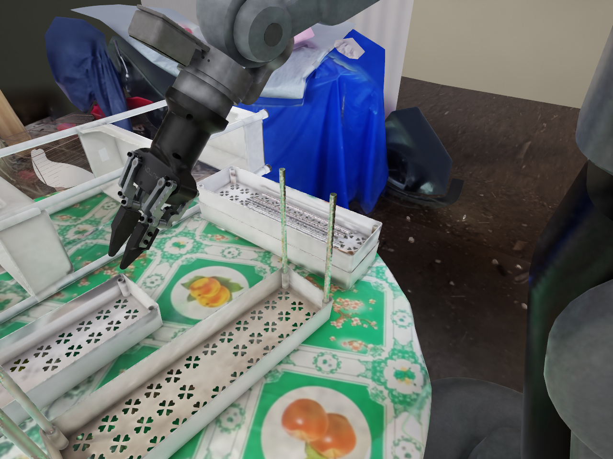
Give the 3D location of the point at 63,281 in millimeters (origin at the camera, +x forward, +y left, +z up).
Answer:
(556, 372, -80)

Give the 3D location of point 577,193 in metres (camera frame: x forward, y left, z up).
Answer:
(0.262, -0.195, 0.026)

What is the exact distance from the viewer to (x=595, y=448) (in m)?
0.216

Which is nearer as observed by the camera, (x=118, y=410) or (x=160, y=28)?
(x=160, y=28)

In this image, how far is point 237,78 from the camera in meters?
0.367

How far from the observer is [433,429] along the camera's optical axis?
66.1 cm

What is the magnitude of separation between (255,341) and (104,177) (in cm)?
33.5

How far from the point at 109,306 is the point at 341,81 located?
96.6 centimetres

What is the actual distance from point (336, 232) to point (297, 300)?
136 millimetres

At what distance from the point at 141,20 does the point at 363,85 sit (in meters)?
1.016

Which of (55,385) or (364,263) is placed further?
(364,263)

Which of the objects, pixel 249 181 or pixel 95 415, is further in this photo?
pixel 249 181

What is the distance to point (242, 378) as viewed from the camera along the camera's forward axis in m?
0.412

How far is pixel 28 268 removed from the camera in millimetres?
510

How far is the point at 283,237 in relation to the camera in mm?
504

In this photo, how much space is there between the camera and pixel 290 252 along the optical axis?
23.72 inches

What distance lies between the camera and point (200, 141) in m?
0.385
